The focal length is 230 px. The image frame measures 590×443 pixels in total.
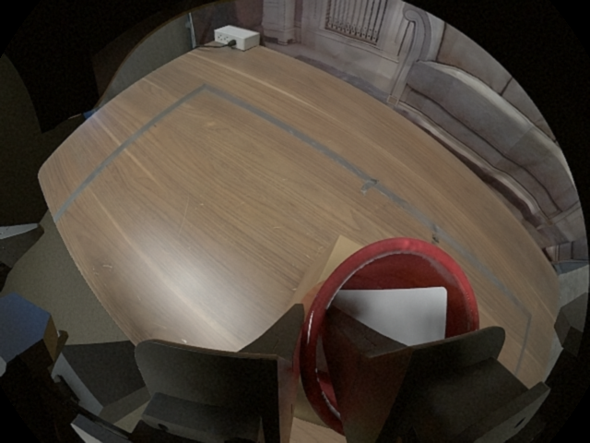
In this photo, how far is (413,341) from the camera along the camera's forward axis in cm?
9.7

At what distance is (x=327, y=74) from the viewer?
1.806 ft

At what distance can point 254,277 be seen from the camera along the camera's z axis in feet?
1.053

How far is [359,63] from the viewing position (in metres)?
0.483

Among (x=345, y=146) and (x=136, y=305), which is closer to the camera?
(x=136, y=305)

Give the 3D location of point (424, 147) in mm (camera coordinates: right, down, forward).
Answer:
(317, -182, 489)

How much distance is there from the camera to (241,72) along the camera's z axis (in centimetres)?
50.7

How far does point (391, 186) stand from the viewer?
1.378ft

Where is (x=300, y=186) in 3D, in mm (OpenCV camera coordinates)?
(9, -58, 390)

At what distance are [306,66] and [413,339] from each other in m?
0.673

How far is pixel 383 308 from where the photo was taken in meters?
0.116

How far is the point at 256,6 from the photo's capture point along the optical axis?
0.467 m

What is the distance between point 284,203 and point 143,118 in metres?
0.385

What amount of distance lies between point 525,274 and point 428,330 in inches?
25.16

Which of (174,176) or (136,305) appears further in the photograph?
(174,176)

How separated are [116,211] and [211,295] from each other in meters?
0.231

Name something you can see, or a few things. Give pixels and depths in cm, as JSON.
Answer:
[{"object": "white power outlet box", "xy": [242, 37], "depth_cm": 51.5}]

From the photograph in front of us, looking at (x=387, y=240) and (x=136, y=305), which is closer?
(x=387, y=240)
